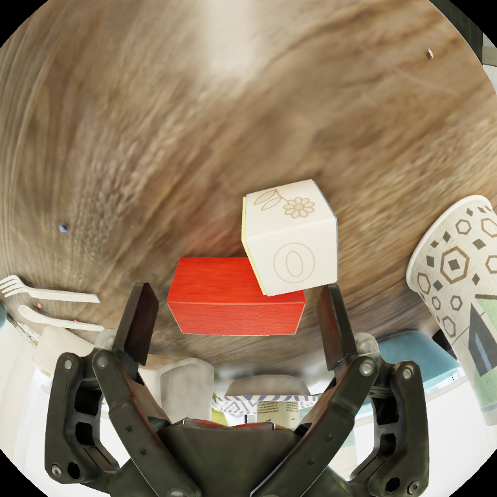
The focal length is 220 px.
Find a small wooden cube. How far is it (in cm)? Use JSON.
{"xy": [271, 231], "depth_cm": 6.4}
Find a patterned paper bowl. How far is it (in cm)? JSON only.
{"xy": [236, 393], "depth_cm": 22.1}
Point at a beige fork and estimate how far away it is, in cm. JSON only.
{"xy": [52, 296], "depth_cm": 13.2}
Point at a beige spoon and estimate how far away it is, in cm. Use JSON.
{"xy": [26, 310], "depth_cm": 16.5}
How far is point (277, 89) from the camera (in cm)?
6.1
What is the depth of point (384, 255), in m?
0.111
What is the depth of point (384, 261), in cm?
11.5
